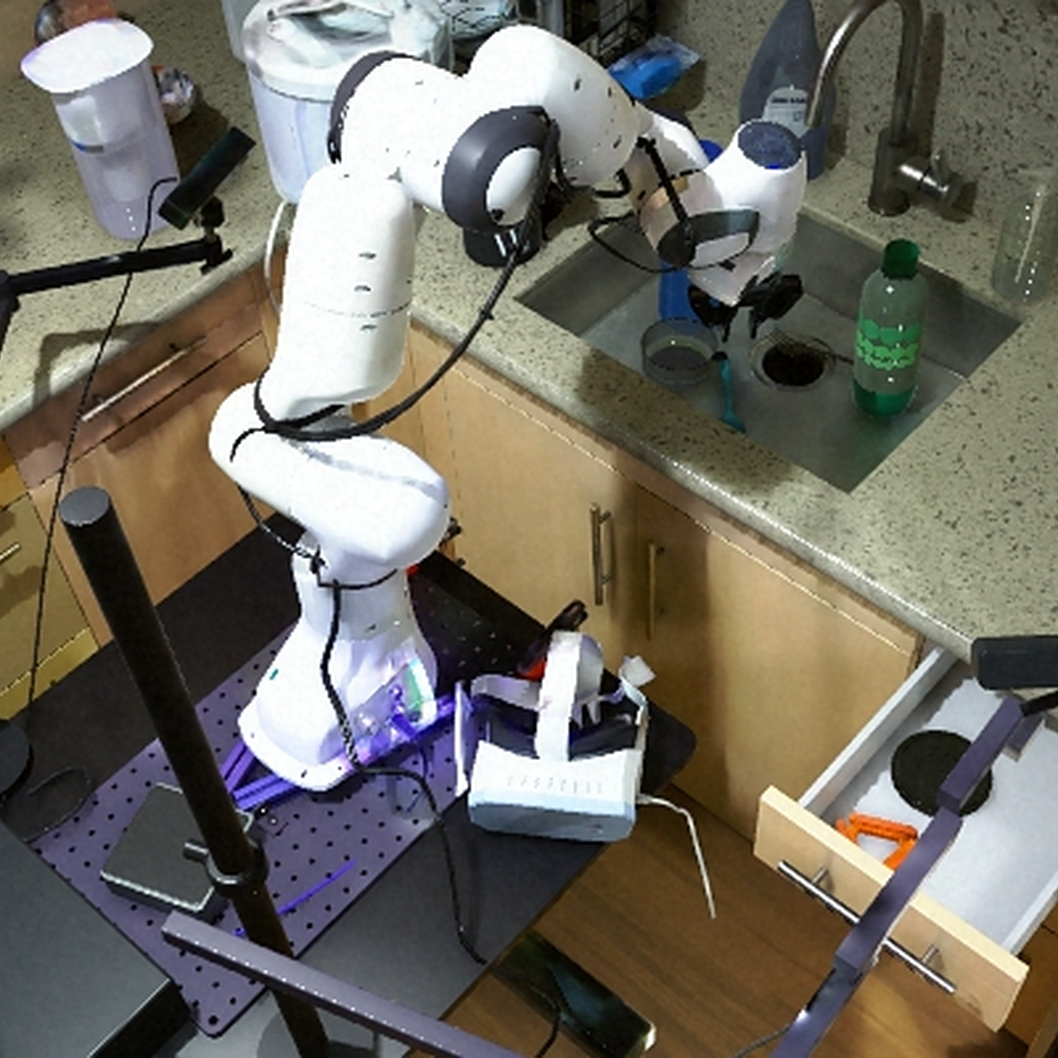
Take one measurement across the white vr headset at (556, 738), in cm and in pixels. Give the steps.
True span: about 21.0 cm
Endpoints: (546, 835), (568, 632)
Span in the image = sqrt((568 - 546)^2 + (835 - 632)^2) = 204 px
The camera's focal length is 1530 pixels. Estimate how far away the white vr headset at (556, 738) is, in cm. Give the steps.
Depth = focal length * true span / span in the image = 1530 * 21.0 / 204 = 157.5 cm
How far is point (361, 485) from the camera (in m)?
1.356
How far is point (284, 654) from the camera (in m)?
1.601
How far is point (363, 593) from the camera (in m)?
1.486
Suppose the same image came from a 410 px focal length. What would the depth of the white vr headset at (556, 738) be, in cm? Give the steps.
Depth = focal length * true span / span in the image = 410 * 21.0 / 204 = 42.2 cm
